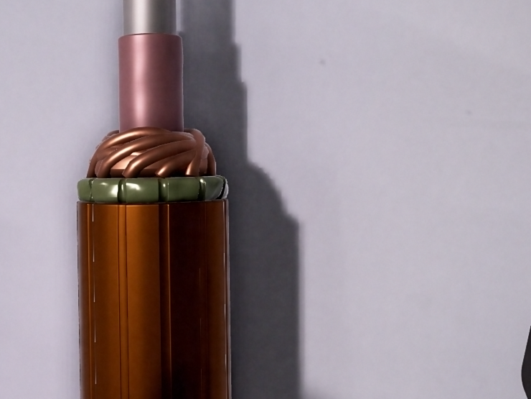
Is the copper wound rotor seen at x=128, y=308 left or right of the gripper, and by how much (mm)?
Left 12 mm
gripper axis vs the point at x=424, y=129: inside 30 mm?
No
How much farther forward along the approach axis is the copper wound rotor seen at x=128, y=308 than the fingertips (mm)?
47 mm
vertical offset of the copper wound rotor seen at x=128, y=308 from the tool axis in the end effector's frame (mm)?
Down 21 mm
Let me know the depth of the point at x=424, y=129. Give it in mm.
194 mm
